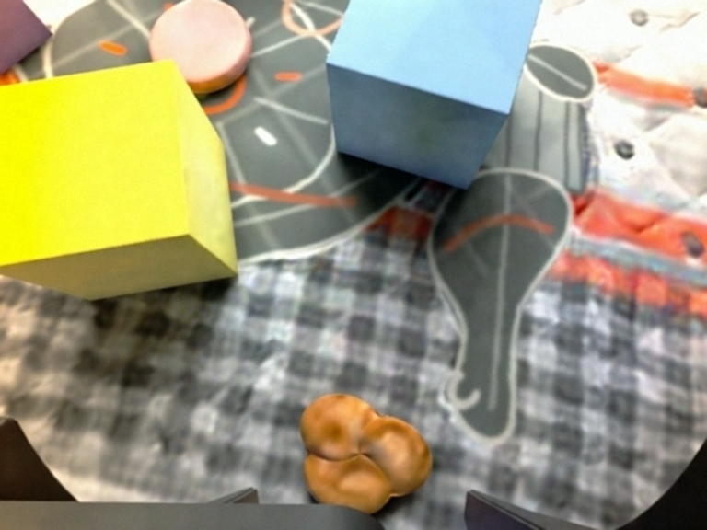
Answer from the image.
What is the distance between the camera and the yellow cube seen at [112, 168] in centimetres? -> roughly 14.2 cm
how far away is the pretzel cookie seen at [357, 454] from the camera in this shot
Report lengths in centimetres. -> roughly 17.0 cm
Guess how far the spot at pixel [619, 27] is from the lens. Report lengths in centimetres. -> roughly 21.7 cm
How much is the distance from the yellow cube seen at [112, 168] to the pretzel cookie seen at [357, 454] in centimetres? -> roughly 12.6 cm
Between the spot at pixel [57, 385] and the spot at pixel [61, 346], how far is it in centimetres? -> roughly 1.5 cm
